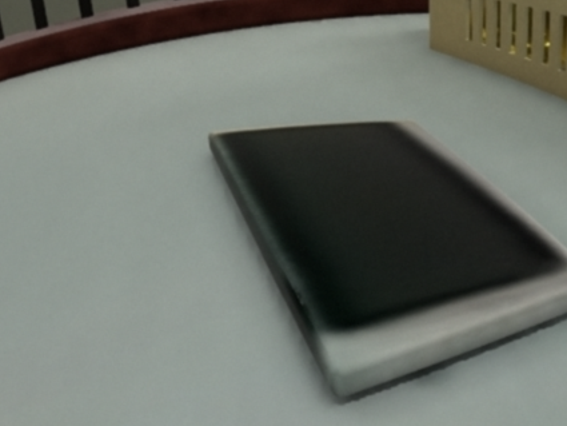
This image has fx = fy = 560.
(1) Which one is less deep in the scene, the black phone at pixel (407, 231) or the surface at (314, 317)?
Options: the surface at (314, 317) | the black phone at pixel (407, 231)
Solution: the surface at (314, 317)
(2) camera to the surface at (347, 162) longer than camera to the surface at (196, 30)?
Options: Yes | No
Solution: No
(3) Does the camera see the surface at (379, 375) from a shorter distance than the surface at (426, 135)?
Options: No | Yes
Solution: Yes
(4) Along the viewing direction, how far away is the surface at (384, 299)?
Options: 7.6 cm | 4.8 cm | 19.7 cm | 12.3 cm
Solution: 12.3 cm
(5) distance the surface at (314, 317) and the black phone at pixel (407, 231)
Options: 4.3 cm | 2.6 cm
Solution: 4.3 cm
(6) Quick one: depth of the surface at (440, 329)?
Options: 6.6 cm | 11.2 cm
Solution: 11.2 cm
